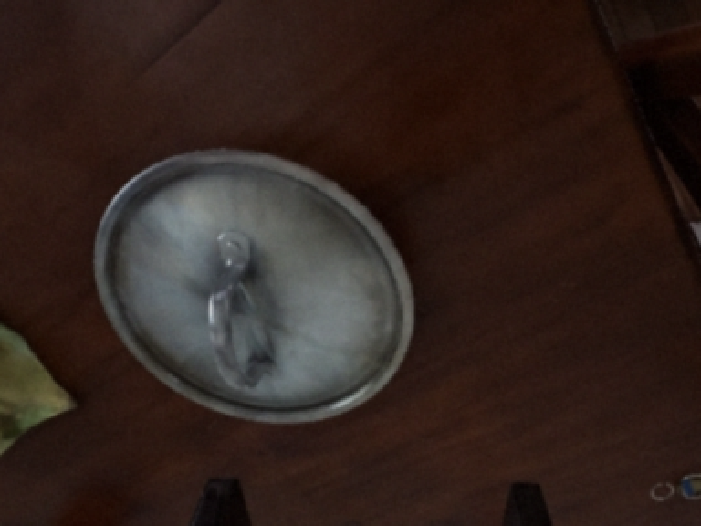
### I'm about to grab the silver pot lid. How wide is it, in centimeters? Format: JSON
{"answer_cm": 18.9}

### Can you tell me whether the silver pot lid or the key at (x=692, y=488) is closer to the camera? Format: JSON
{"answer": "silver pot lid"}

